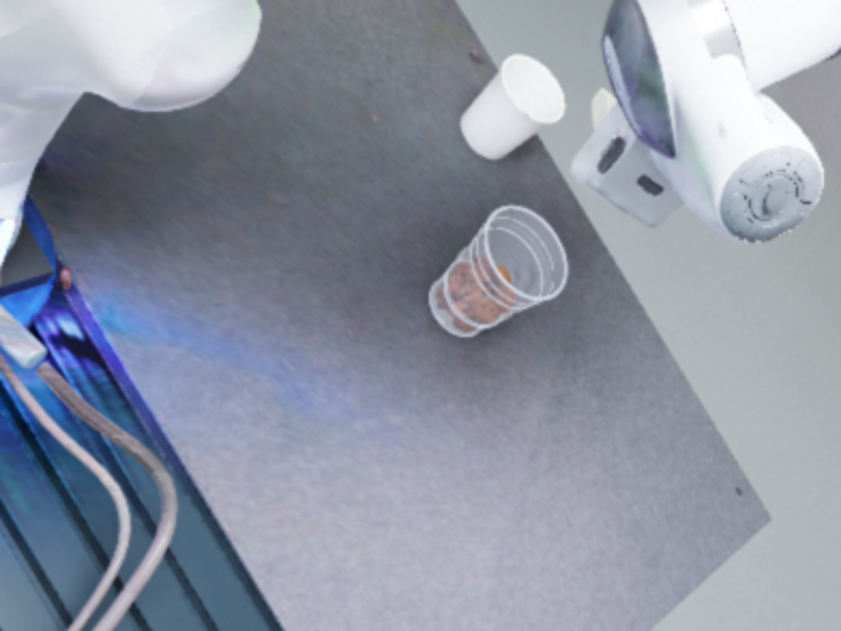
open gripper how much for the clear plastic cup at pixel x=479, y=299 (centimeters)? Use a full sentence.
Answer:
To fit around the clear plastic cup at pixel x=479, y=299, the fingers should spread 8cm.
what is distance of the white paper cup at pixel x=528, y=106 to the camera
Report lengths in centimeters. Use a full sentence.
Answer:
From where the picture was taken, the white paper cup at pixel x=528, y=106 is about 134cm away.
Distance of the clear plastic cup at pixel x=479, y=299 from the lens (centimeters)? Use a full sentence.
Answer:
The distance between the camera and the clear plastic cup at pixel x=479, y=299 comes out to 113cm.
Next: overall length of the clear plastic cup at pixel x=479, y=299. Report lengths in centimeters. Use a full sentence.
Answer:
The estimate for the length of the clear plastic cup at pixel x=479, y=299 is 14cm.
